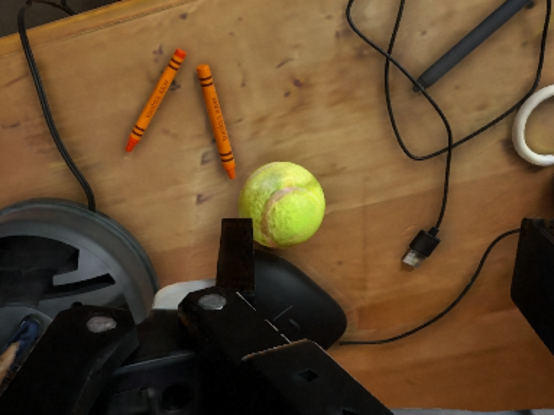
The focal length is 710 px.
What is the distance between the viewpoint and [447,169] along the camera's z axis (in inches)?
20.81

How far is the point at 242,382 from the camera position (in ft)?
0.32

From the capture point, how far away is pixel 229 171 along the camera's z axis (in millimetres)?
531

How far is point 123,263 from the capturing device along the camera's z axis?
51.7 centimetres

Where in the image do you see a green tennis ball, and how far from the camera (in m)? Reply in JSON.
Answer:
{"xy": [290, 197], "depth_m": 0.483}

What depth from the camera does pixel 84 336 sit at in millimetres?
107

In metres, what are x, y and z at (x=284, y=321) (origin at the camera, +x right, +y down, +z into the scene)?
(0.005, 0.088, 0.545)

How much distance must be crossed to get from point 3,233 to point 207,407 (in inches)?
16.63

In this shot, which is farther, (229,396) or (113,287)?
(113,287)

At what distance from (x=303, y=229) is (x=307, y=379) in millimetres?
399

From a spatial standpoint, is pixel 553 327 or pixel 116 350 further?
pixel 553 327

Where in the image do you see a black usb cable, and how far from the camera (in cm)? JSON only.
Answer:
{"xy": [425, 243], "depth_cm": 54.4}

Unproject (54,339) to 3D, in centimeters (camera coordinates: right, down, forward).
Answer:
(-3.4, 2.0, 10.6)

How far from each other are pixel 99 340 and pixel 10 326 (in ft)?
1.35

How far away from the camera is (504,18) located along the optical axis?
0.49 meters

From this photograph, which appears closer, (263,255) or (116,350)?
(116,350)

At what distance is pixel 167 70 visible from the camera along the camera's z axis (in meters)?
0.51

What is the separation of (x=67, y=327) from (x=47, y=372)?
1.2 cm

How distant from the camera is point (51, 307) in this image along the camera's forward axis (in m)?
0.48
